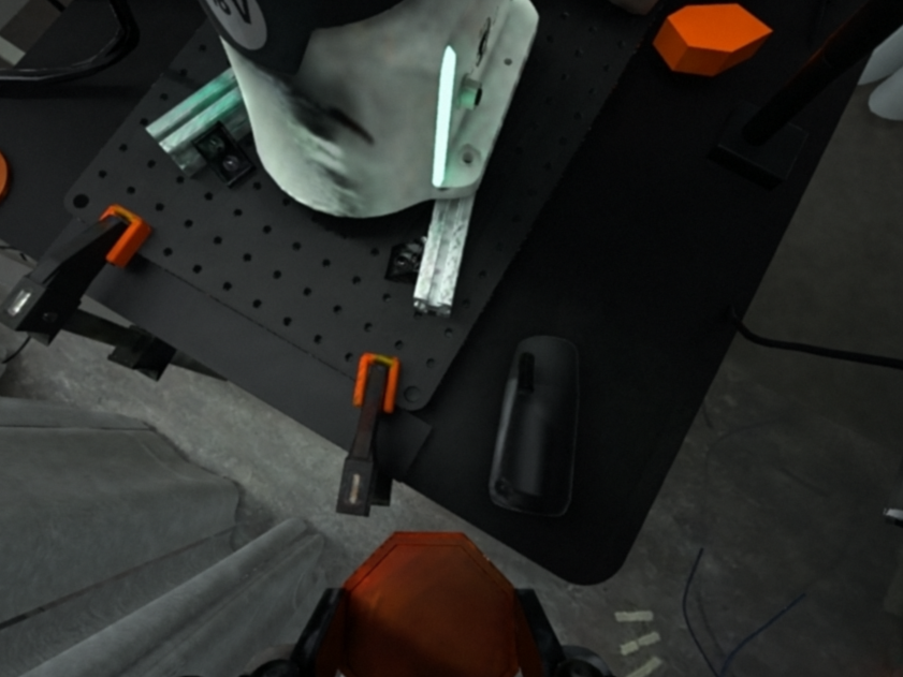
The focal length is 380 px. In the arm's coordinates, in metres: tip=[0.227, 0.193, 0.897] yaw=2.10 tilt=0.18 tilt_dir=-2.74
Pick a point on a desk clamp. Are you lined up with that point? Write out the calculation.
Desk clamp: pixel (363, 491)
Spot straight below the gripper: (426, 465)
Offset right in the image ≈ -0.038 m
Offset up in the image ≈ 0.033 m (measured parallel to the ground, though from here the point appears below the landing spot)
Image right, in the arm's axes = (cos(yaw), sin(yaw)) = (cos(2.10), sin(2.10)) = (-0.505, 0.863)
Image up, in the arm's axes = (-sin(yaw), cos(yaw)) = (-0.863, -0.505)
Move = offset right · image right + offset up · image up = -0.038 · (-0.505, 0.863) + 0.033 · (-0.863, -0.505) = (-0.009, -0.049) m
Target = tip + move = (0.227, 0.193) + (-0.009, -0.049) = (0.218, 0.144) m
Length of the move = √((-0.009)² + (-0.049)²) = 0.050 m
Lined up (within 0.02 m)? 0.050 ≥ 0.02, so no
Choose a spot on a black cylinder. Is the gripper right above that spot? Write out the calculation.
Black cylinder: pixel (537, 393)
Spot straight below the gripper: (426, 465)
Offset right in the image ≈ 0.068 m
Offset up in the image ≈ 0.091 m
Image right, in the arm's axes = (cos(yaw), sin(yaw)) = (cos(2.10), sin(2.10)) = (-0.505, 0.863)
Image up, in the arm's axes = (-sin(yaw), cos(yaw)) = (-0.863, -0.505)
Move = offset right · image right + offset up · image up = 0.068 · (-0.505, 0.863) + 0.091 · (-0.863, -0.505) = (-0.113, 0.013) m
Target = tip + move = (0.227, 0.193) + (-0.113, 0.013) = (0.114, 0.206) m
Length of the move = √((-0.113)² + 0.013²) = 0.114 m
Lined up (within 0.02 m)? 0.114 ≥ 0.02, so no
